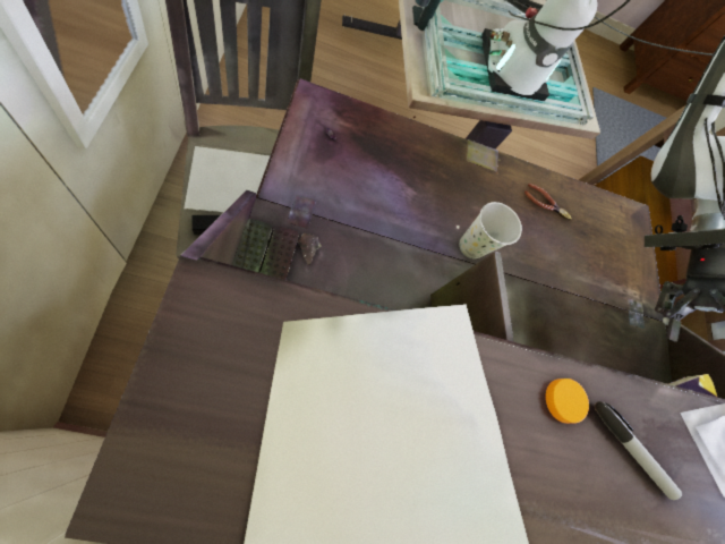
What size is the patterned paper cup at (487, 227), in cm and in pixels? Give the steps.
Physical span ≈ 12.1 cm
Edge pixels: (460, 240), (517, 215)
Span in the image = √((517 − 460)² + (240 − 215)²) = 62 px
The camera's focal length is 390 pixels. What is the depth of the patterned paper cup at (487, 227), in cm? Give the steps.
Distance = focal length × physical span / span in the image = 390 × 12.1 / 62 = 76.1 cm
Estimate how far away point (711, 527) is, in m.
0.49
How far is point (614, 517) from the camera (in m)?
0.46
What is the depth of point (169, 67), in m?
1.31
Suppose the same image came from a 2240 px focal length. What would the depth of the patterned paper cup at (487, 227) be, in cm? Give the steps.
Distance = focal length × physical span / span in the image = 2240 × 12.1 / 62 = 437.2 cm
